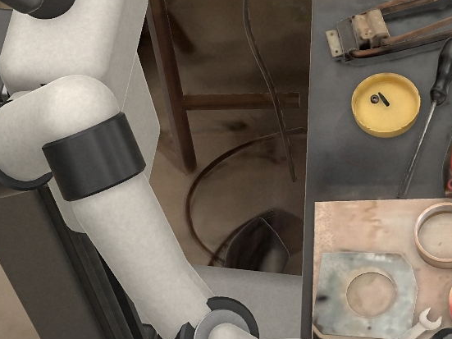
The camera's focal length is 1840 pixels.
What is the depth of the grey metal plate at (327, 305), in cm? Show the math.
True size: about 12.7 cm
Edges: (316, 290), (416, 298)
Apparent size = sqrt((416 - 316)^2 + (298 - 290)^2) = 100 px
Depth = focal length * true size / apparent size = 1840 * 12.7 / 100 = 233.7 cm
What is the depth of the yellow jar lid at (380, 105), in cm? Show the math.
True size: about 9.2 cm
Edges: (351, 105), (420, 105)
Apparent size = 420 - 351 = 69 px
Depth = focal length * true size / apparent size = 1840 * 9.2 / 69 = 245.3 cm
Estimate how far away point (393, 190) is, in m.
2.405
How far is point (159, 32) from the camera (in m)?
2.921
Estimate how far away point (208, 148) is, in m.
3.366
